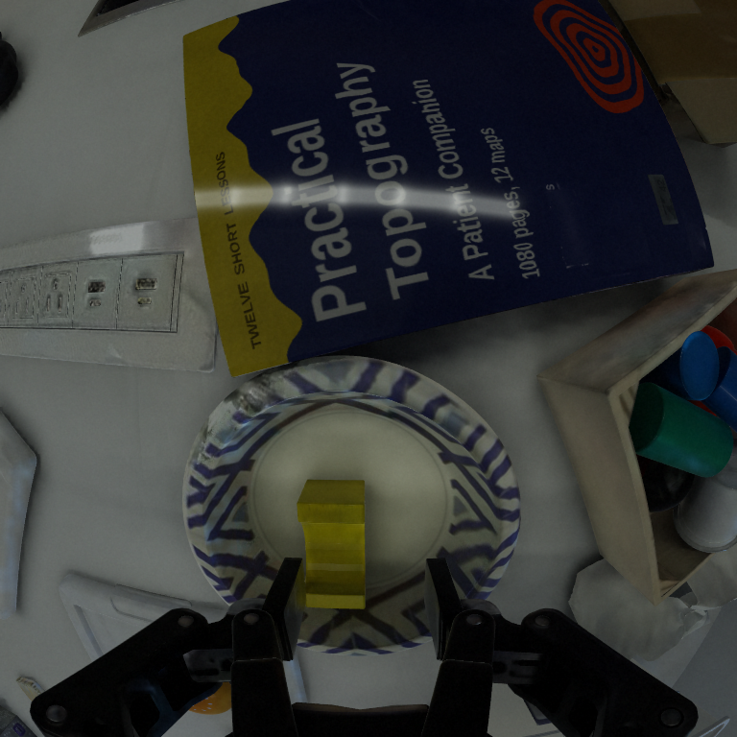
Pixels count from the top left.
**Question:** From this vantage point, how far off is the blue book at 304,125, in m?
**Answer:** around 0.126 m

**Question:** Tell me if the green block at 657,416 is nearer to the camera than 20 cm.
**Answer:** yes

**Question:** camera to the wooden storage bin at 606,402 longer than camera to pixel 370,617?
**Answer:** no

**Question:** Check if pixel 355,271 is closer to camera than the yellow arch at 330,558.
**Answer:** yes

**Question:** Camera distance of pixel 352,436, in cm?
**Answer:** around 17.8 cm

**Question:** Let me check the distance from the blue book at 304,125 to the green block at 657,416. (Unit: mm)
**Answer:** around 178 mm

